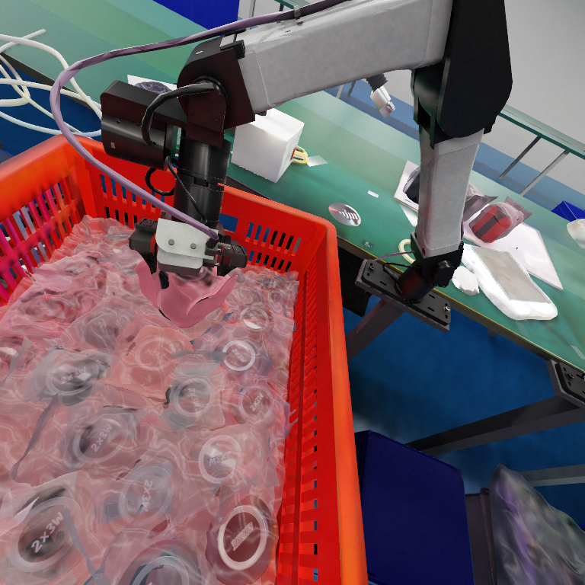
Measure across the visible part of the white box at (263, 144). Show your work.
Actual size ≈ 17.9 cm
Endpoints: (251, 171), (279, 111)
Apparent size = √((279 - 251)² + (171 - 111)²) = 66 px
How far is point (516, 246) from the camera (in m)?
0.943
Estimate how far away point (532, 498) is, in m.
0.829
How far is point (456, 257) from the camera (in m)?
0.460
